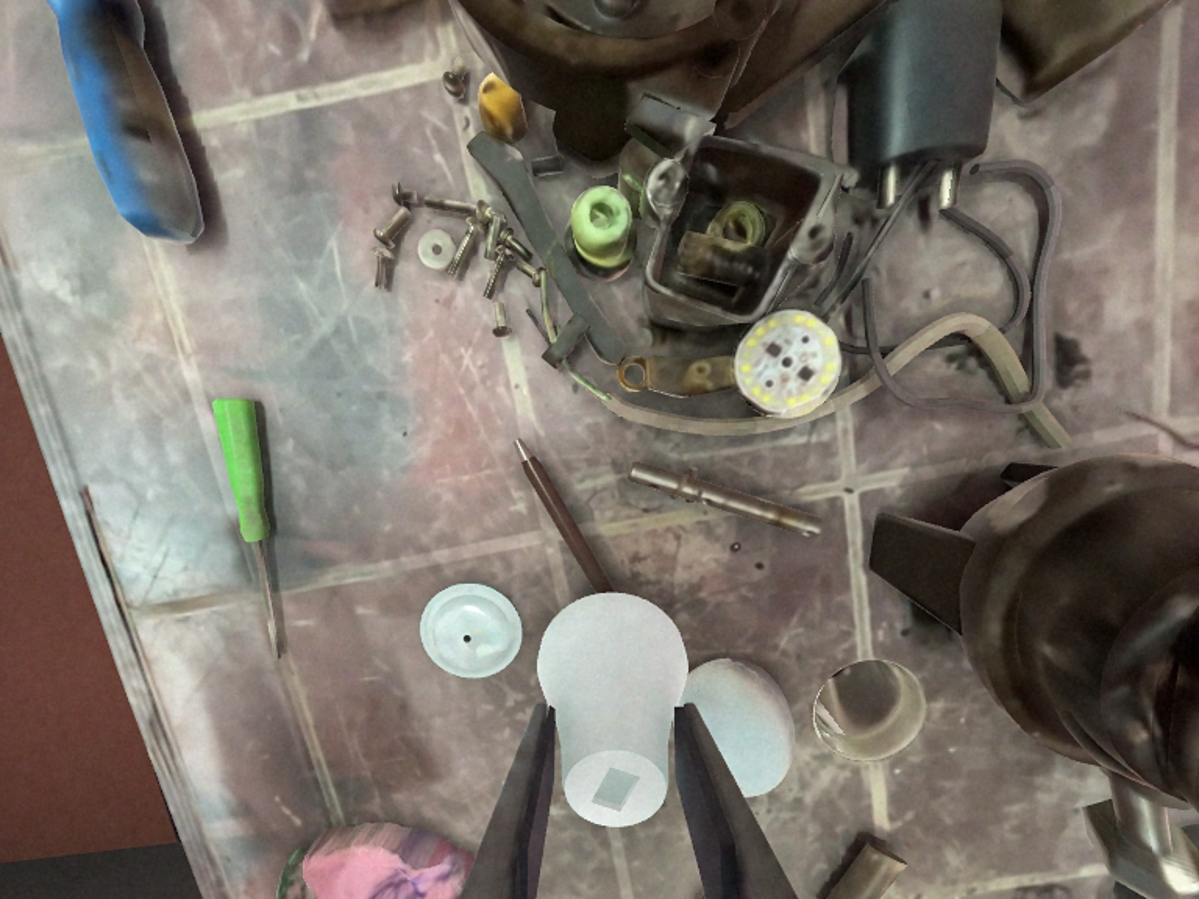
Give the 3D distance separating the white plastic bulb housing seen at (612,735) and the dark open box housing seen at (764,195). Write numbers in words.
Seventeen centimetres
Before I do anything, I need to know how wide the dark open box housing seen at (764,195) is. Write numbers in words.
Six centimetres
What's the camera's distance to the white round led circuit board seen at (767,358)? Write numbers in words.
Fourteen centimetres
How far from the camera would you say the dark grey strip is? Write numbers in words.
Fourteen centimetres
